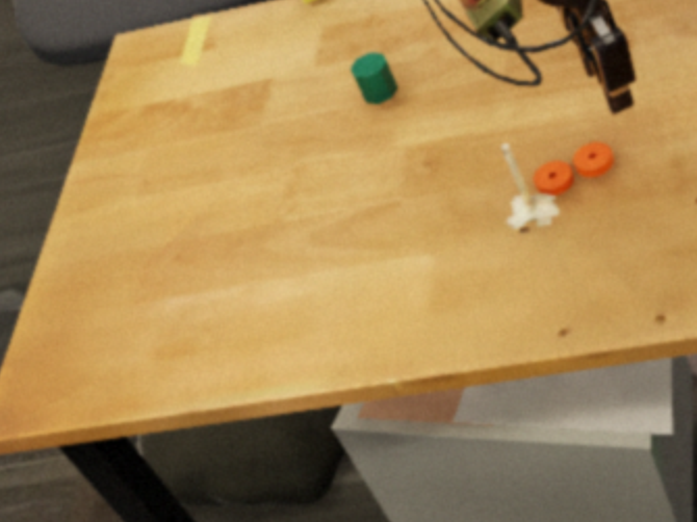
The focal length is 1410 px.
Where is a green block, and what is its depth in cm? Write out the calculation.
Position in the image: (377, 73)
Edges: (364, 55), (385, 101)
Span in the image = √((385 − 364)² + (101 − 55)²) = 51 px
Real span ≈ 5.2 cm
Depth = focal length × real span ÷ span in the image = 1410 × 5.2 ÷ 51 = 143.8 cm
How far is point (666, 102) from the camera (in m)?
1.332
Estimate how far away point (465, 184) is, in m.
1.337
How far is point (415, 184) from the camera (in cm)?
135.8
